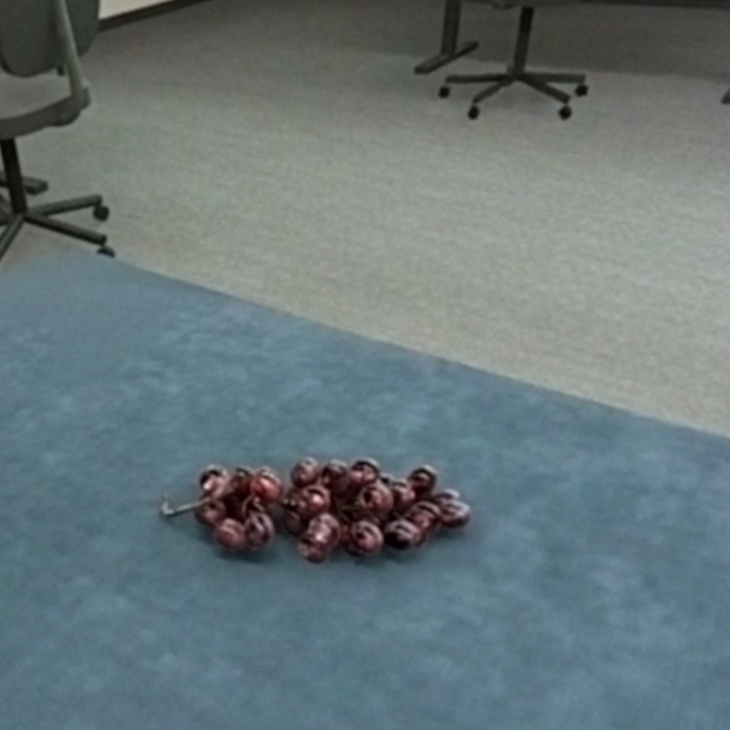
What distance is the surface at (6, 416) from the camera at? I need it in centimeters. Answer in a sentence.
The surface at (6, 416) lies at roughly 55.1 centimetres from the camera.
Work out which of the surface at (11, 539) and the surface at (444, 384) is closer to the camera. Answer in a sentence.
Of the surface at (11, 539) and the surface at (444, 384), nearest the camera position is the surface at (11, 539).
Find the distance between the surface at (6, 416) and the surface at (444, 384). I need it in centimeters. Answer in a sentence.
The distance separating the surface at (6, 416) and the surface at (444, 384) is roughly 31.7 centimetres.
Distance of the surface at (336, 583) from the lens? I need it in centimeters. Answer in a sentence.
The camera is separated from the surface at (336, 583) by 43.9 centimetres.
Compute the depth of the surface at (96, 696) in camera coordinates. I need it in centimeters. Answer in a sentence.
The camera's distance to the surface at (96, 696) comes out to 36.1 centimetres.
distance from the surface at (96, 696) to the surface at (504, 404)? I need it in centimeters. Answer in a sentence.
Measured point to point, the surface at (96, 696) and the surface at (504, 404) are 34.7 centimetres apart.
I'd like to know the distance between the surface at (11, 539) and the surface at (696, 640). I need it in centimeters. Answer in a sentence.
The straight-line distance between the surface at (11, 539) and the surface at (696, 640) is 36.7 centimetres.
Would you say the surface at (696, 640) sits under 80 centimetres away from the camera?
yes
